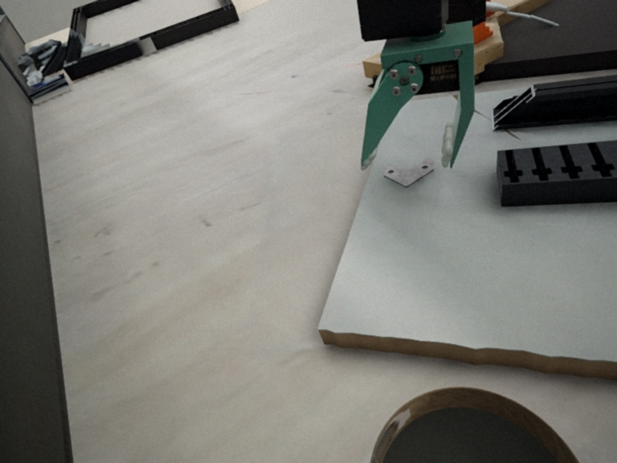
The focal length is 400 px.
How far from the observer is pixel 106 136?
23.20 inches

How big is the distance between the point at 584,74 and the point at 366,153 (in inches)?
10.00

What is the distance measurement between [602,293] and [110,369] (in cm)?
27.1

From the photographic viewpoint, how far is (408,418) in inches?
7.68

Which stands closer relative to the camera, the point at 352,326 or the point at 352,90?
the point at 352,326

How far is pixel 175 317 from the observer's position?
10.60 inches

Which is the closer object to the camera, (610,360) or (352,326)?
(610,360)

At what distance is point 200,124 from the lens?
1.722 feet

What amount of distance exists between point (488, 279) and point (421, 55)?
12.4 centimetres

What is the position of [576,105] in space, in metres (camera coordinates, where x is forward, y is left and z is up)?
(0.286, -0.189, 0.089)

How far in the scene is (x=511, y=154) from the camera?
0.260m

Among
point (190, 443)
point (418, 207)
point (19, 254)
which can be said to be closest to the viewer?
point (190, 443)

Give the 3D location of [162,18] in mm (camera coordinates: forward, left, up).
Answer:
(1077, 388, 567)

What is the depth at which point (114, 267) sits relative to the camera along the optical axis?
332mm

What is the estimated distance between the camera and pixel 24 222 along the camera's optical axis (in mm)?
363

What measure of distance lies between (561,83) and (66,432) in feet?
1.246

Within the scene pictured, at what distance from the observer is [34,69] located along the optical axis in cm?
102.1

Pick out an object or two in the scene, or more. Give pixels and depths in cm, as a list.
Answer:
- black metal profile rail (544,98): 28.1 cm
- black holder (598,176): 22.0 cm
